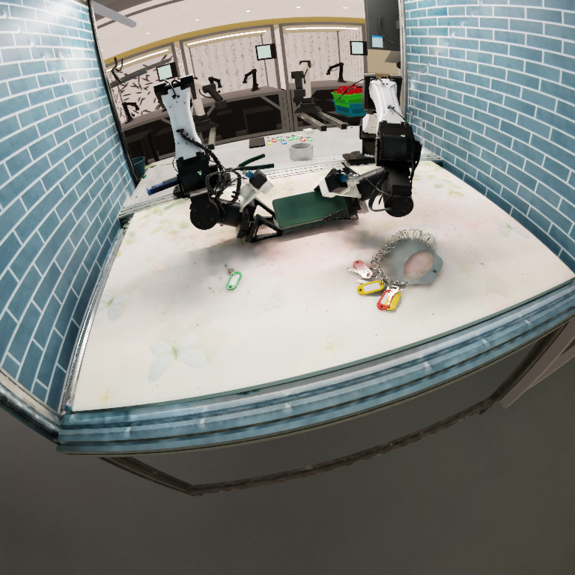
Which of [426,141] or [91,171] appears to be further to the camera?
[426,141]

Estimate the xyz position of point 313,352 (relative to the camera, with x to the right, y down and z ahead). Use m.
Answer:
(0.038, 0.097, 0.427)

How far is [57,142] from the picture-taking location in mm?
502

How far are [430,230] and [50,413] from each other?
86.0 cm

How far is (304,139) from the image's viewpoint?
120.7 centimetres

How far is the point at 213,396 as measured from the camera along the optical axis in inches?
15.59

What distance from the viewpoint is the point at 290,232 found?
2.176 ft

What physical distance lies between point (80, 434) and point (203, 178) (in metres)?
0.538

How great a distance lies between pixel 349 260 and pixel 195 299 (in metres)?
0.310

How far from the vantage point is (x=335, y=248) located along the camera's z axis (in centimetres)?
60.2

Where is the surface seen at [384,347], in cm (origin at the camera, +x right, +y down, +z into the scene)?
(14.6, 9.1, 41.7)

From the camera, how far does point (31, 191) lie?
1.368 feet

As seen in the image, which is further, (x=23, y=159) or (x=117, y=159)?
(x=117, y=159)

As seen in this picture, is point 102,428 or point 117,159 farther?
point 117,159

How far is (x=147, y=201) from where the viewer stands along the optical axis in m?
0.922

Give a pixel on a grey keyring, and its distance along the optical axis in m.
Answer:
(397, 263), 0.543 m

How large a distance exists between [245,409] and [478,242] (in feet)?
1.990

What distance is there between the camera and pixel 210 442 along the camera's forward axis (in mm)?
346
